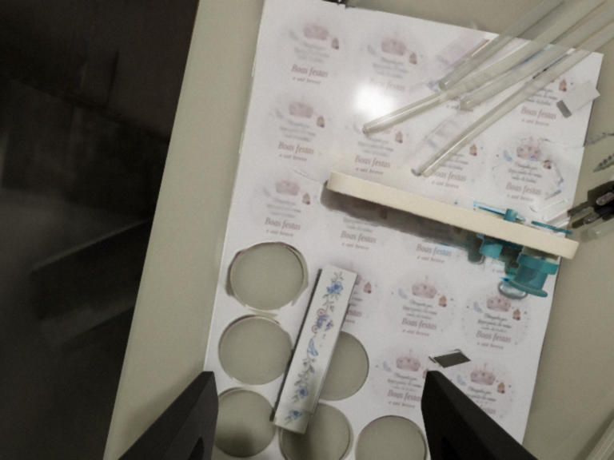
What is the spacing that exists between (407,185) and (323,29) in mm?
108

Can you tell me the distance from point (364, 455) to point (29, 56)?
39.5 centimetres

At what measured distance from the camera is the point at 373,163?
8.86 inches

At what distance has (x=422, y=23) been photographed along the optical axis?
22.2cm

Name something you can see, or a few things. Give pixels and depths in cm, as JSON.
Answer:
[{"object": "clear glue stick", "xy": [582, 53], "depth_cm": 21.6}, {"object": "cream circle cutter", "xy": [532, 271], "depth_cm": 21.1}, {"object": "small dark grey parallelogram", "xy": [446, 358], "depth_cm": 22.9}, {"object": "blue floral strip", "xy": [311, 356], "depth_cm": 22.1}, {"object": "rectangular snippet", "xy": [572, 100], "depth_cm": 22.1}]

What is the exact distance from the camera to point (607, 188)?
230 mm

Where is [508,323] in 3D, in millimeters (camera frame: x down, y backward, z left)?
(60, -231, -128)

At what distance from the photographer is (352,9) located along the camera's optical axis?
0.726 feet

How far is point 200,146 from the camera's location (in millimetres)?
229

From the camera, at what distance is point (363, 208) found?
0.227 meters

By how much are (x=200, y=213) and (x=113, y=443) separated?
161 millimetres

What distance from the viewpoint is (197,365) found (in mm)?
235

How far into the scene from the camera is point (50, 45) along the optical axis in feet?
1.021

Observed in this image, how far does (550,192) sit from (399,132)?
0.336ft

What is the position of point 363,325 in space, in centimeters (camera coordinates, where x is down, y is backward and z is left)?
(6.1, -23.1, -3.6)
